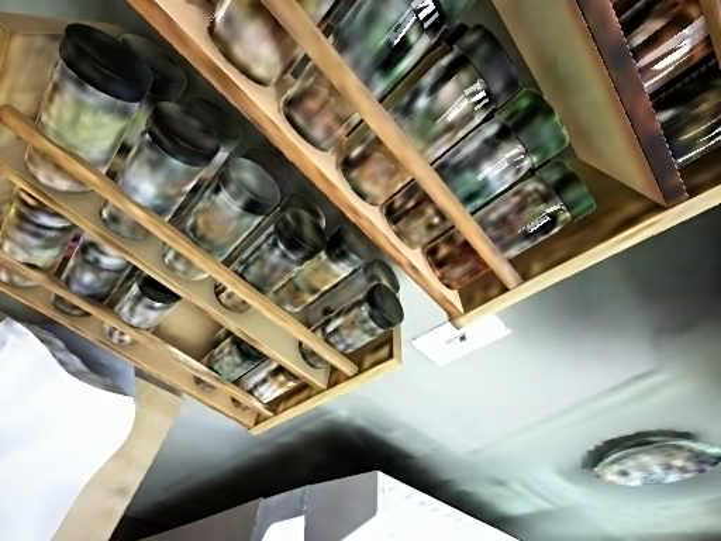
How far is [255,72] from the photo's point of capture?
16.0cm

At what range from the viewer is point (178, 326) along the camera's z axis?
352 mm

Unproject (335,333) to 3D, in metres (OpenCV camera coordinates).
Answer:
(-0.022, 0.055, 0.269)

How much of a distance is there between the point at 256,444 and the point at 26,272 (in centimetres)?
53.6

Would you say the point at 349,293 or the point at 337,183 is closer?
the point at 337,183

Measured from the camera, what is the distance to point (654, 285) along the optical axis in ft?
1.116

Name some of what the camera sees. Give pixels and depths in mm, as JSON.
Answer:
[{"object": "spice rack jar", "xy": [107, 71], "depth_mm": 164}]

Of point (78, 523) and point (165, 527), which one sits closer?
point (78, 523)

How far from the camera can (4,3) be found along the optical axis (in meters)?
0.220

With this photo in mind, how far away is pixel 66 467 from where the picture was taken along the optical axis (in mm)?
278

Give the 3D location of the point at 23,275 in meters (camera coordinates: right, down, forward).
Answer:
(-0.286, 0.004, 0.258)

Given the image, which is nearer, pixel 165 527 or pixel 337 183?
pixel 337 183

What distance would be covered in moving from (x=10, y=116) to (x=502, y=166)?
0.285 meters

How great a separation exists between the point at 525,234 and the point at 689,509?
105.6 centimetres

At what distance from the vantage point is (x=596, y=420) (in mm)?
515

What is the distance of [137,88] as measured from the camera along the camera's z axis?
17.7 centimetres

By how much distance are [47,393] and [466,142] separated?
40.4cm

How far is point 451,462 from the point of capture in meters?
0.644
